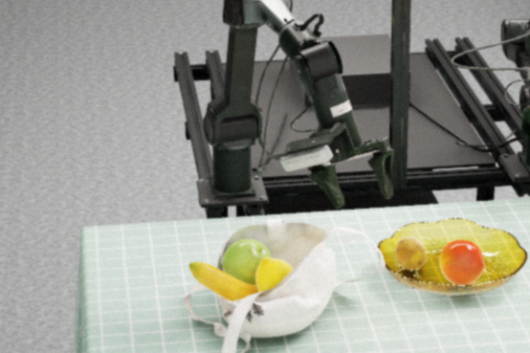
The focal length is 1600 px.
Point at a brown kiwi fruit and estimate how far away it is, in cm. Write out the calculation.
Location: (409, 251)
Edge pixels: (410, 236), (410, 269)
Size in the image = 269 - 236 = 33 px
Real size ≈ 5.8 cm
Depth = focal length * real size / size in the image = 1600 * 5.8 / 33 = 281.2 cm
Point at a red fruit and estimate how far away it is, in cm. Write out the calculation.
Location: (468, 260)
Edge pixels: (442, 272), (481, 252)
Size in the image = sqrt((481 - 442)^2 + (272 - 252)^2) = 44 px
Real size ≈ 7.2 cm
Depth = focal length * real size / size in the image = 1600 * 7.2 / 44 = 261.8 cm
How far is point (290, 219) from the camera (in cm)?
289.8
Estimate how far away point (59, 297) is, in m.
4.251
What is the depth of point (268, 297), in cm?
249.4
